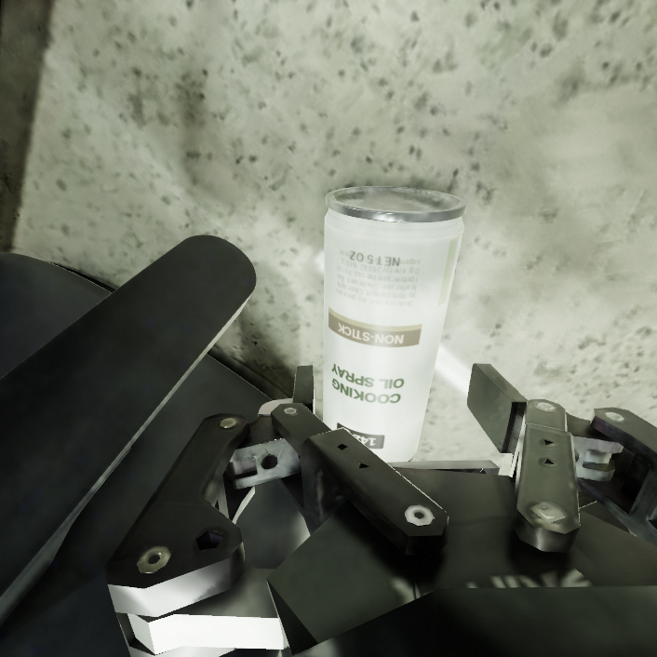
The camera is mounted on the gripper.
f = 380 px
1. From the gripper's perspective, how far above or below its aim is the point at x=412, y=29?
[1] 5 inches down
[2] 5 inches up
2
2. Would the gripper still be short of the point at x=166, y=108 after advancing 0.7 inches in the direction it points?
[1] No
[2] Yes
2
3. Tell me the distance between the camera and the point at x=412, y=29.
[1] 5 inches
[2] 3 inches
1
